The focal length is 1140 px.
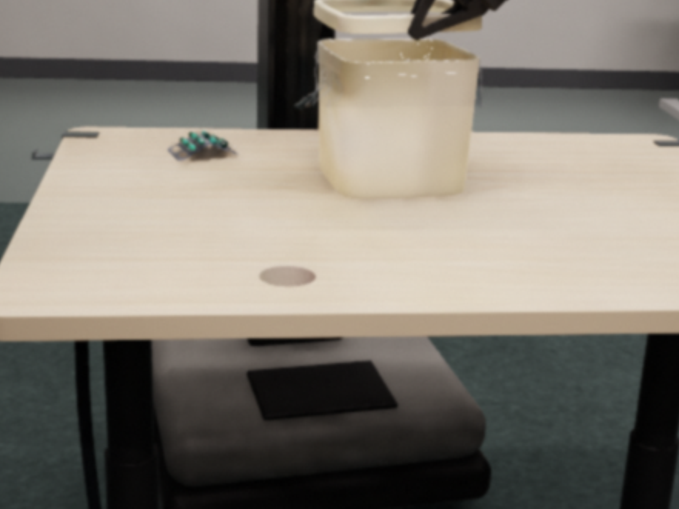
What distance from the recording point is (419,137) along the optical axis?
1.207m

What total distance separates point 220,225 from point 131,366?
8.38 inches

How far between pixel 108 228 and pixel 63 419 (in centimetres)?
98.0

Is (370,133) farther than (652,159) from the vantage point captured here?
No

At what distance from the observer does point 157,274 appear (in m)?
1.001

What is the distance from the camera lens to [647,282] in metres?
1.021

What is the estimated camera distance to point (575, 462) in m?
1.910

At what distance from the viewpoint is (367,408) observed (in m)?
1.650

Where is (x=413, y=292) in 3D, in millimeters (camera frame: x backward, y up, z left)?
(-980, -33, -64)

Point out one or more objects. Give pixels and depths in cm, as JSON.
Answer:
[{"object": "green capsule blister pack", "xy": [202, 139], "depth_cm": 133.5}, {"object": "cream plastic bin", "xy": [438, 153], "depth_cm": 121.9}, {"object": "white ring", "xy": [356, 25], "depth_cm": 115.0}]

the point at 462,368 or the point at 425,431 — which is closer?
the point at 425,431

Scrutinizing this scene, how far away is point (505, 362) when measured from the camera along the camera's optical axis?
2.265 meters

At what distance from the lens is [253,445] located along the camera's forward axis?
1.588 meters

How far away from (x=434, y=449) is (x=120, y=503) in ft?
1.749

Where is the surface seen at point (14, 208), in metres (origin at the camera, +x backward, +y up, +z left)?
(-3.050, 0.122, 0.860)

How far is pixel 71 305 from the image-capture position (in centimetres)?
93.2

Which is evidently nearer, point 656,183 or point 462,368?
point 656,183

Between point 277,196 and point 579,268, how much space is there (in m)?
0.345
